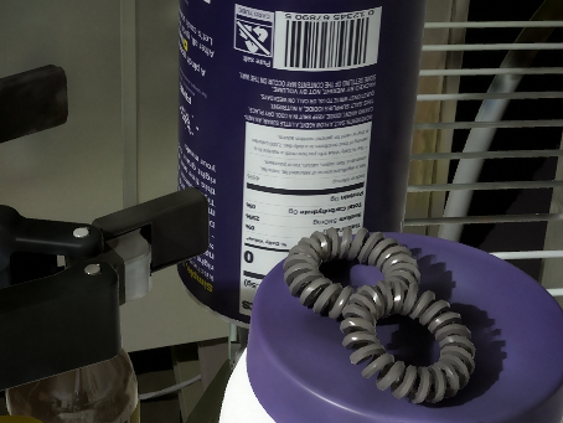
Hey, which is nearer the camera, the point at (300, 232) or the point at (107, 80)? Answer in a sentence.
Of the point at (300, 232) and the point at (107, 80), the shallower in depth is the point at (300, 232).
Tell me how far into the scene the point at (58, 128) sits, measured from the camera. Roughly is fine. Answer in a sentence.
In camera coordinates, the point at (58, 128) has a depth of 6 ft.
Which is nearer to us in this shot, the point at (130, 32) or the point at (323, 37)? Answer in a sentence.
Of the two, the point at (130, 32) and the point at (323, 37), the one nearest the camera is the point at (323, 37).
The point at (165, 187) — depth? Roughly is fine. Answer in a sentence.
The distance between the camera and the point at (165, 187) comes out to 7 ft.
